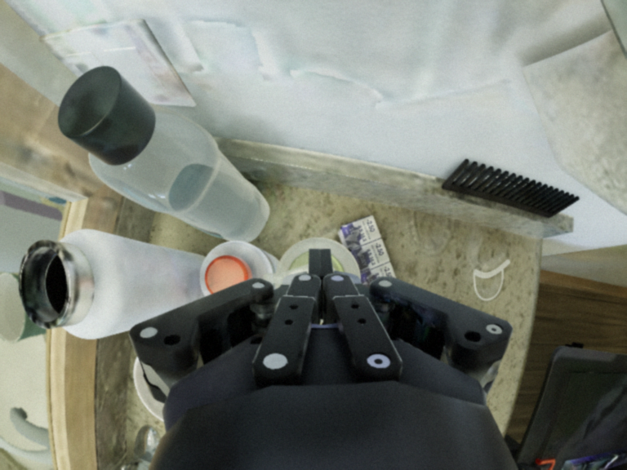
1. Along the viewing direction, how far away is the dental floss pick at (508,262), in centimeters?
Estimated at 37.4 cm.
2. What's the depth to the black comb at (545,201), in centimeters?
It's roughly 28.2 cm from the lens.
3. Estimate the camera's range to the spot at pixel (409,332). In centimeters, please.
12.0 cm, roughly.
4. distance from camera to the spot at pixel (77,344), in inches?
I'd say 10.0 in.
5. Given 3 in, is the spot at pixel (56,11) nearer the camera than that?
Nope.
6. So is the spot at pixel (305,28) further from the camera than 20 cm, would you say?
Nope.
